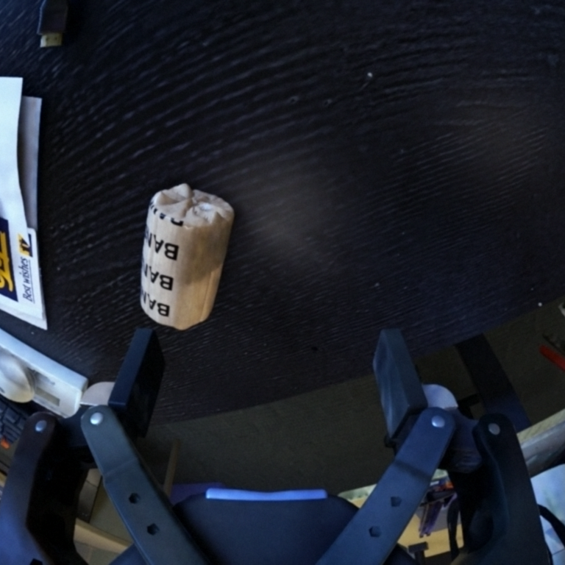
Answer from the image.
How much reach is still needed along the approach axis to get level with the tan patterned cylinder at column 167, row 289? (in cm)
I'd say 4.7 centimeters.

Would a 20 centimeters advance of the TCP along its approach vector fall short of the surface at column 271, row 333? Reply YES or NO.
NO.

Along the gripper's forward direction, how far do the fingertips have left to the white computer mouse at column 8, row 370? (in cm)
Roughly 6.7 centimeters ahead of the tips.

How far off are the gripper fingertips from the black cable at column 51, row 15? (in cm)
That's about 21.9 centimeters.

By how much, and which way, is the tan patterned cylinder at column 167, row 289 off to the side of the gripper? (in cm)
5.9 centimeters to the left.

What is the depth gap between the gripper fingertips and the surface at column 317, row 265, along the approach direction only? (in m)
0.093 meters from the fingertips.

